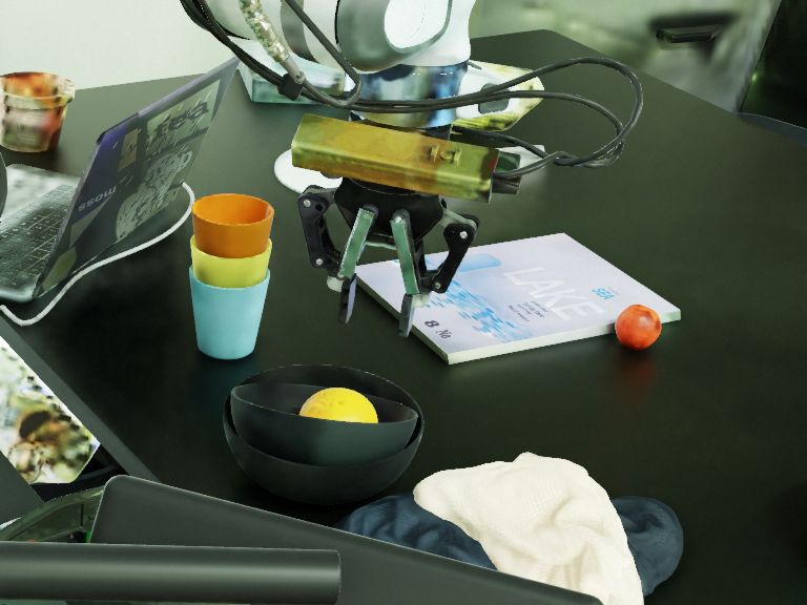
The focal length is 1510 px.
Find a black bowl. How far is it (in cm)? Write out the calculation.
Location: (292, 481)
Opposite edges: (226, 434), (421, 434)
Size in the image = 421 − 226 = 195 px
Actual size ≈ 17.0 cm
Distance from the camera = focal length × actual size / size in the image = 1510 × 17.0 / 195 = 131.6 cm
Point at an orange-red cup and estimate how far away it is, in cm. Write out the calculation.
Location: (250, 225)
Opposite edges: (193, 225), (270, 225)
Size in the image = 270 − 193 = 77 px
Actual size ≈ 7.2 cm
Distance from the camera = focal length × actual size / size in the image = 1510 × 7.2 / 77 = 141.2 cm
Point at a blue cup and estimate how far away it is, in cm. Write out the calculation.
Location: (225, 329)
Opposite edges: (193, 311), (261, 314)
Size in the image = √((261 − 193)² + (314 − 311)²) = 68 px
Actual size ≈ 6.5 cm
Distance from the camera = focal length × actual size / size in the image = 1510 × 6.5 / 68 = 144.3 cm
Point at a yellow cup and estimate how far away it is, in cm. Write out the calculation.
Location: (228, 271)
Opposite edges: (192, 260), (267, 264)
Size in the image = √((267 − 192)² + (264 − 260)²) = 75 px
Actual size ≈ 7.1 cm
Distance from the camera = focal length × actual size / size in the image = 1510 × 7.1 / 75 = 142.9 cm
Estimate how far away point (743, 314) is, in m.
1.668
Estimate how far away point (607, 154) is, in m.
2.082
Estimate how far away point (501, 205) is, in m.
1.884
